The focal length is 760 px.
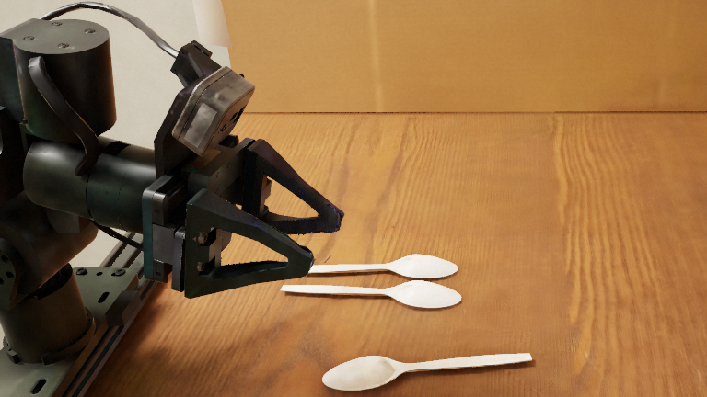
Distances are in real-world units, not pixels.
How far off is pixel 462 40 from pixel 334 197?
0.963 ft

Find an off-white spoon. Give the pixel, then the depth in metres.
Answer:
(376, 375), 0.602 metres

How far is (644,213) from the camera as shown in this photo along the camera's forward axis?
31.43 inches

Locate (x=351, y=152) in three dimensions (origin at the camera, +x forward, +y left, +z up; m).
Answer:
(0.980, 0.003, 0.060)

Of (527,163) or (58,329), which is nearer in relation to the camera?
(58,329)

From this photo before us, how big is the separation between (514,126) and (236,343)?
51.5 centimetres

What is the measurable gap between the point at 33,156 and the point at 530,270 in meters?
0.451

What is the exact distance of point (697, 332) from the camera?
24.93 inches

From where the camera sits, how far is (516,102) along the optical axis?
1.036 meters

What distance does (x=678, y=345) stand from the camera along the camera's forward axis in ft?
2.036

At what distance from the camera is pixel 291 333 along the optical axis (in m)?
0.673

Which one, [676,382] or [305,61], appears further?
[305,61]

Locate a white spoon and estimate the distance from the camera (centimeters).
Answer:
(414, 295), 68.8 centimeters

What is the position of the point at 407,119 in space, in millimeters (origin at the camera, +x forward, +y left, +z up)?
(1057, -74, 110)

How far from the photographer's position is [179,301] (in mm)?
727

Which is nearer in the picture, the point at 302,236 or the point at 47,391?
the point at 47,391

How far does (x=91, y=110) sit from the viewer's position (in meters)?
0.475

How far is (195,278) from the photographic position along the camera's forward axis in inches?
18.29

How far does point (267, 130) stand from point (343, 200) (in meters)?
0.240
